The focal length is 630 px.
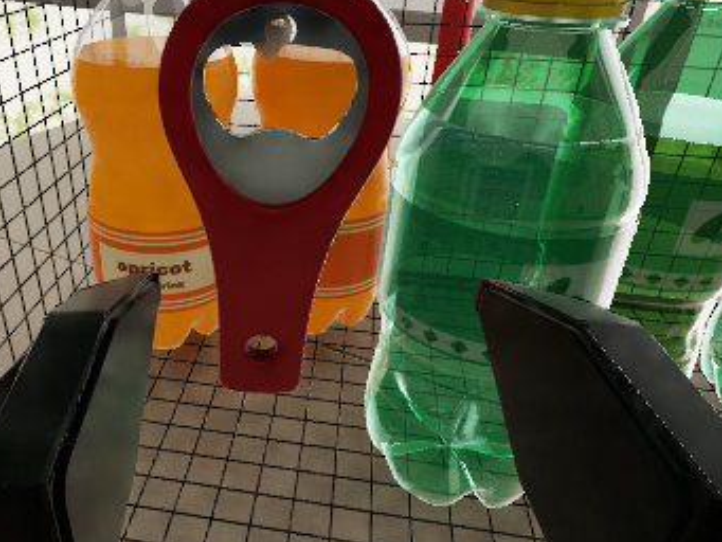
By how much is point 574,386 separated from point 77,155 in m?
0.497

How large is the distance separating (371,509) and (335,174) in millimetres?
128

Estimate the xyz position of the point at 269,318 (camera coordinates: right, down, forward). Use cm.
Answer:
(-2.2, 1.1, 14.3)

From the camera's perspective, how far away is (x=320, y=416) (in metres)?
0.256

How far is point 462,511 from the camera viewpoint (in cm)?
22.5

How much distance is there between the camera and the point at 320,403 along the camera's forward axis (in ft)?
0.862

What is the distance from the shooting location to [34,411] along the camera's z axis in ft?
0.185

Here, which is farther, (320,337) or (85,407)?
(320,337)

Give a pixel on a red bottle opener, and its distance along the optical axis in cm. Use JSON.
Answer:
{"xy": [242, 185], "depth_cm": 12.8}

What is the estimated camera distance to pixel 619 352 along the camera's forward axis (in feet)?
0.250

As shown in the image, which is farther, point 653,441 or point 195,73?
point 195,73

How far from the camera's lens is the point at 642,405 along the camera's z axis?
0.070 metres

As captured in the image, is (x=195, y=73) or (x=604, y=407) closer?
(x=604, y=407)

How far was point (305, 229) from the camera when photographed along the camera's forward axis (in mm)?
133

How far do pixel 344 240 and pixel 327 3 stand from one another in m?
0.150

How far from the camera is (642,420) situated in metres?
0.069

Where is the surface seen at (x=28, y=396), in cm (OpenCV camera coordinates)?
(-3.3, 1.3, 5.8)

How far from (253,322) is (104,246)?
12.3 cm
